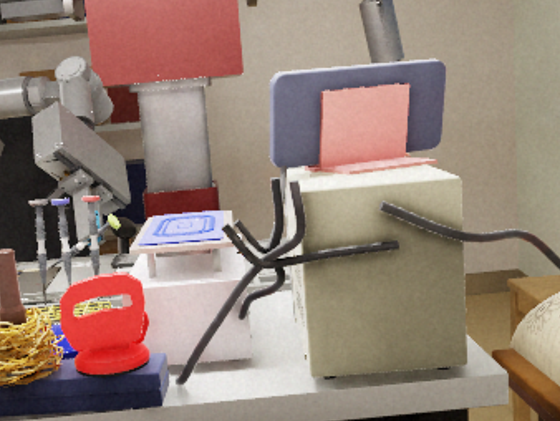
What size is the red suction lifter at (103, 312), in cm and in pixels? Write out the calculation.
True span ≈ 7.4 cm
Edge pixels: (99, 275), (111, 376)
Span in pixels = √((111 - 99)² + (376 - 275)²) = 102 px
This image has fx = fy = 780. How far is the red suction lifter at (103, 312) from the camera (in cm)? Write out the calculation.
Distance from the camera = focal length · true span / span in pixels = 780 · 7.4 / 102 = 56.6 cm
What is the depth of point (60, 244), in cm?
258.2
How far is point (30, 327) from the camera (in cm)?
57.2
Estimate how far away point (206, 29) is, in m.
1.345
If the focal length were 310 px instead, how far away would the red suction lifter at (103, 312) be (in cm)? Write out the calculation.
Distance from the camera = focal length · true span / span in pixels = 310 · 7.4 / 102 = 22.5 cm
